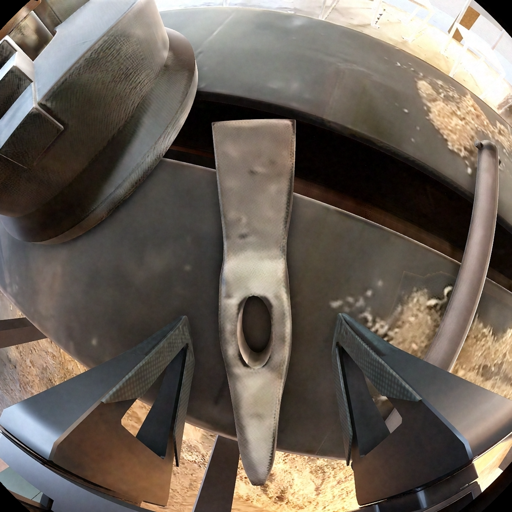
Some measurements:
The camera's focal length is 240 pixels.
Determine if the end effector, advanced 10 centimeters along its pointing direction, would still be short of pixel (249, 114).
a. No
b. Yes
b
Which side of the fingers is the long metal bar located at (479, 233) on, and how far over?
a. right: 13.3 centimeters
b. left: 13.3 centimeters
a
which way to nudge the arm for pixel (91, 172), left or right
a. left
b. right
a
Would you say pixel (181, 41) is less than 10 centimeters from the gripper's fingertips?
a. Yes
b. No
b
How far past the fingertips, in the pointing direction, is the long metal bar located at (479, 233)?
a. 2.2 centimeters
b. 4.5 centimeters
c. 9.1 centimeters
a
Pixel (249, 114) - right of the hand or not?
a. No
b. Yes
a
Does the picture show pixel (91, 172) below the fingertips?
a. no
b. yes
a
